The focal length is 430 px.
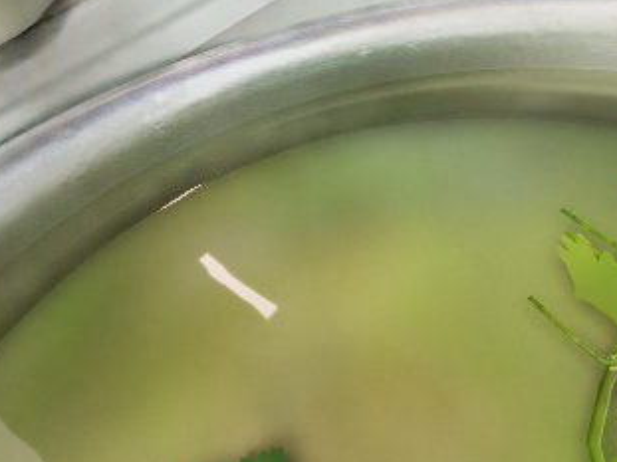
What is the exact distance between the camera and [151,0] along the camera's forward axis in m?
0.292

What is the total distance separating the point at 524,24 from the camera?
0.274 metres

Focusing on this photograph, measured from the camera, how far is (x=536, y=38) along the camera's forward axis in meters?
0.275

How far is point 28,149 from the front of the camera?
0.746 feet

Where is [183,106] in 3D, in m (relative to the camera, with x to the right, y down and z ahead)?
(-0.067, -0.059, 0.260)

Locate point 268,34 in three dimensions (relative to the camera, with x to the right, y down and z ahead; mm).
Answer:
(-20, -99, 273)

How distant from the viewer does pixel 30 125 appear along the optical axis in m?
0.265

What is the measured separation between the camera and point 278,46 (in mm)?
271

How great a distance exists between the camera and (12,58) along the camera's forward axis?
248mm

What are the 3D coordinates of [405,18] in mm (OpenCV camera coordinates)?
(57, -109, 277)

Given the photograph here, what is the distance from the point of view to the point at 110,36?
281 mm

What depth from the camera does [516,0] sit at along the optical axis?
273 mm
